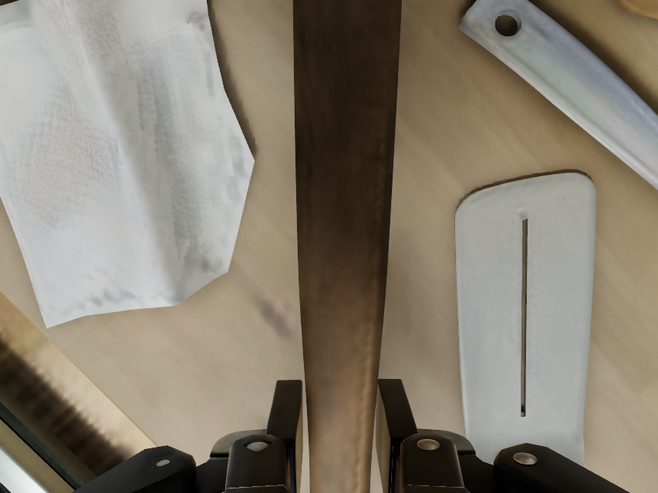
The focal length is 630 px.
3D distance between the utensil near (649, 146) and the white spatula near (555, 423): 14 centimeters
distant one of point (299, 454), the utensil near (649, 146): The utensil near (649, 146)
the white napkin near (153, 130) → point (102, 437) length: 19 centimeters
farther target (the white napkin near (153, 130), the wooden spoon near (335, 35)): The white napkin
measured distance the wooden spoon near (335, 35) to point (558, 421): 23 centimeters
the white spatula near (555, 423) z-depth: 31 centimeters
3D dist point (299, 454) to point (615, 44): 23 centimeters
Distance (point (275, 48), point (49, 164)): 11 centimeters
